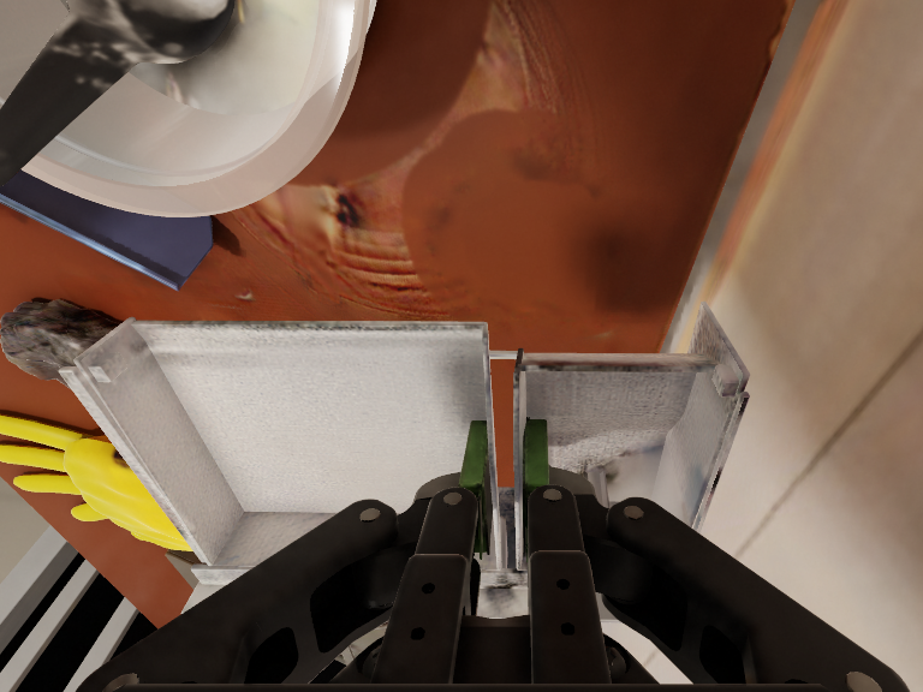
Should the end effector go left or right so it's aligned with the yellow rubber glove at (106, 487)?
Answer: left
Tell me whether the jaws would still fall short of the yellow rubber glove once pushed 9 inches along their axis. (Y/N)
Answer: N
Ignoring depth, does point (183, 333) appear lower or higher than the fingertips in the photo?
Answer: higher
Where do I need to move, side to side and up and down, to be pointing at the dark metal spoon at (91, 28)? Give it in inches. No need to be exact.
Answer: left: 5, up: 5
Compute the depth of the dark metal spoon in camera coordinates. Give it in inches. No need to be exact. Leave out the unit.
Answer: 5
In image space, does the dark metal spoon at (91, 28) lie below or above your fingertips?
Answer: above
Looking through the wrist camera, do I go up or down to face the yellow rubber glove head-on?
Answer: down
